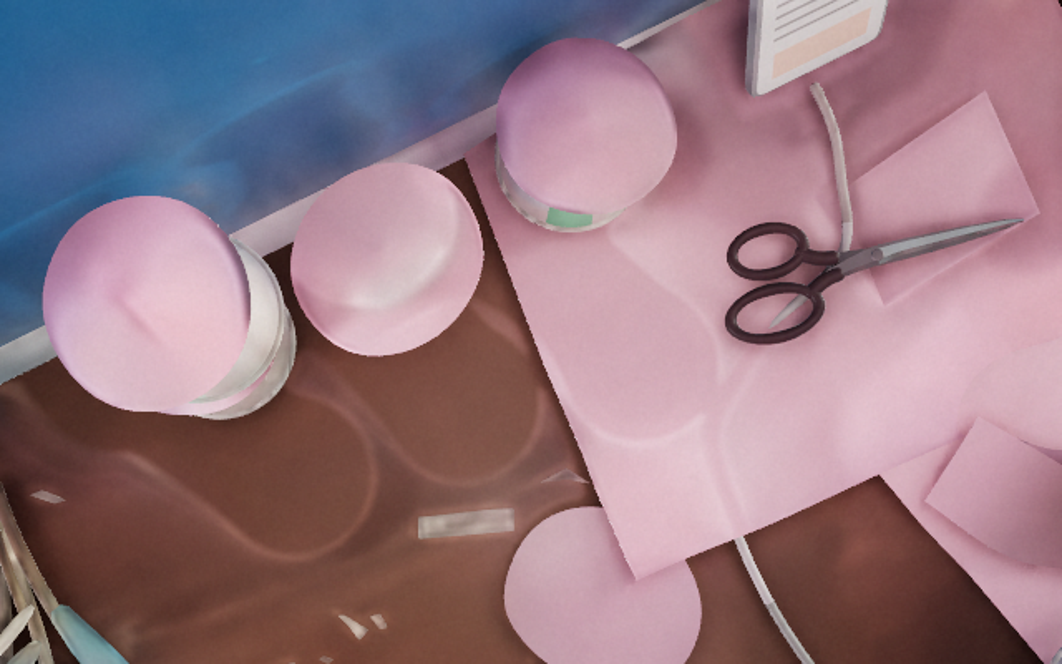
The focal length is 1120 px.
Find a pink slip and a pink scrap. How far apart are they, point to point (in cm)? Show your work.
Pink slip: pixel (926, 185), depth: about 52.7 cm
Pink scrap: pixel (988, 468), depth: about 52.4 cm
Difference across the image: about 13.6 cm
Depth difference = 52.7 - 52.4 = 0.3 cm
Straight-line distance = sqrt(difference across the image^2 + depth difference^2) = sqrt(13.6^2 + 0.3^2) = 13.6 cm
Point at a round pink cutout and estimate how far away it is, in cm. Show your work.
Pixel: (556, 596)
Opposite edges: (504, 585), (696, 585)
Apparent span = 696 - 504 = 192 px
Actual span: about 9.0 cm
Depth = focal length * actual span / apparent span = 1120 * 9.0 / 192 = 52.5 cm
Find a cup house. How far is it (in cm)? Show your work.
Pixel: (571, 113)
Opposite edges: (496, 135), (676, 135)
Apparent span = 676 - 496 = 180 px
Actual span: about 7.5 cm
Depth = focal length * actual span / apparent span = 1120 * 7.5 / 180 = 46.7 cm
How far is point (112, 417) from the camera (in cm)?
53.3
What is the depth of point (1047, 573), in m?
0.53
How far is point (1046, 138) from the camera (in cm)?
54.0
